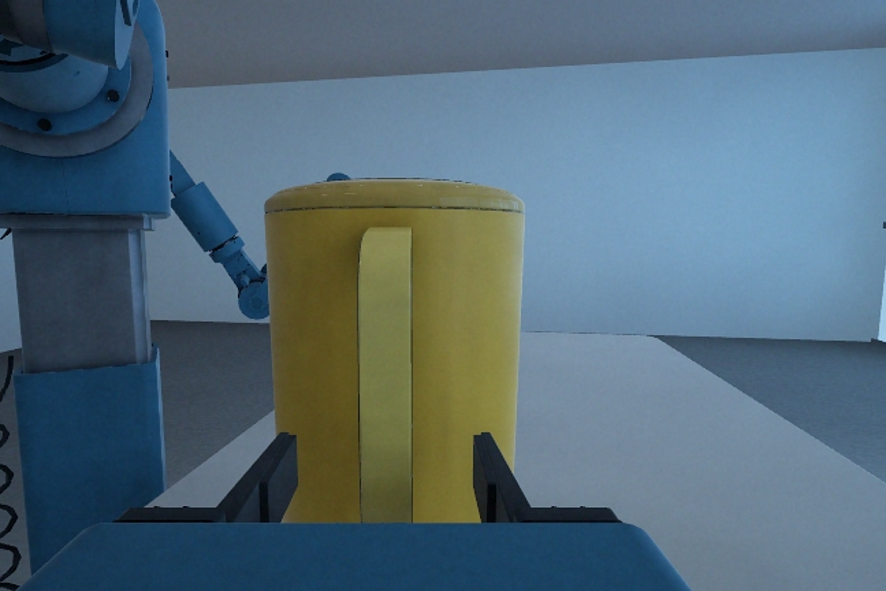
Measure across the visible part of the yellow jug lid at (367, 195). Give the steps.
Actual size ≈ 12.0 cm
Edge pixels: (273, 195), (515, 195)
Apparent size = 515 - 273 = 242 px
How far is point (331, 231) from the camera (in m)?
0.226
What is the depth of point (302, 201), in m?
0.231
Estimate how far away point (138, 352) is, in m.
0.605
